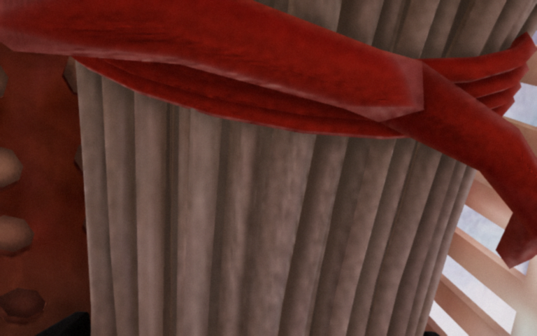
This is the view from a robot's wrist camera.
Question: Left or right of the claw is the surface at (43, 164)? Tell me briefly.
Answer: Left for the surface at (43, 164).

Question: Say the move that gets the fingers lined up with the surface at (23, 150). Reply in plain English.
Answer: Needs 0.057 m to the left and 0.043 m up to point at the surface at (23, 150).

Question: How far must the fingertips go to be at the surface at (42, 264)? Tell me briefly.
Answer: 0.061 m, roughly.

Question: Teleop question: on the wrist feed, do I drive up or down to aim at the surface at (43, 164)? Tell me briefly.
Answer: Camera frame says up.

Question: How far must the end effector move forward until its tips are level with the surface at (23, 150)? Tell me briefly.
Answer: I'd say 0.017 m.

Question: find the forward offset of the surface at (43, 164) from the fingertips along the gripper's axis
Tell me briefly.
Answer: About 0.018 m, forward only.

